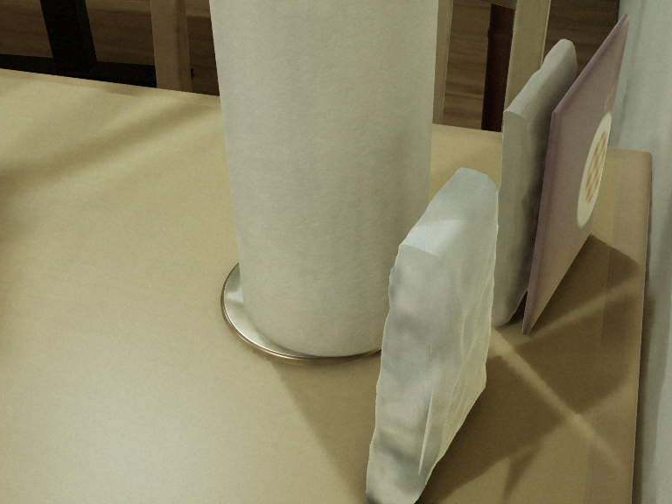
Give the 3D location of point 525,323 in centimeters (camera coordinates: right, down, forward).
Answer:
(13.9, 5.2, 70.7)

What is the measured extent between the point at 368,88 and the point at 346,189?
7.0 centimetres

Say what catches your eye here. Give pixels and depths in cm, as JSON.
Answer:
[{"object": "white bag", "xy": [463, 255], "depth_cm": 51.4}, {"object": "purple food box", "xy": [584, 144], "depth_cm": 66.6}]

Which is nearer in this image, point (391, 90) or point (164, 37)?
point (391, 90)

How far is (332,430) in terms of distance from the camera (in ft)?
2.128

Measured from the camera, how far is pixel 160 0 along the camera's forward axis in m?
1.153

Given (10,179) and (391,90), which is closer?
(391,90)

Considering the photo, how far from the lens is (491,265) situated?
54.6 cm

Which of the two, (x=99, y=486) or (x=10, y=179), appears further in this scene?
(x=10, y=179)

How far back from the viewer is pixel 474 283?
0.531 meters

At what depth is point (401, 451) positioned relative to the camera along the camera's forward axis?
0.573 metres

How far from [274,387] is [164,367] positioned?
8.3cm

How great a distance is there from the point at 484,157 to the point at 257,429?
374 millimetres

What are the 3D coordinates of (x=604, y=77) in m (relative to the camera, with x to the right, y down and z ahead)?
(0.183, -0.119, 0.659)

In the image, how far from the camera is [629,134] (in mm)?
1326

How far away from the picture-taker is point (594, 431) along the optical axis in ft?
2.105

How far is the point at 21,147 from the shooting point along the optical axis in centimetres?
93.1

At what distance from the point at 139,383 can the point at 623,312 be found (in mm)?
363
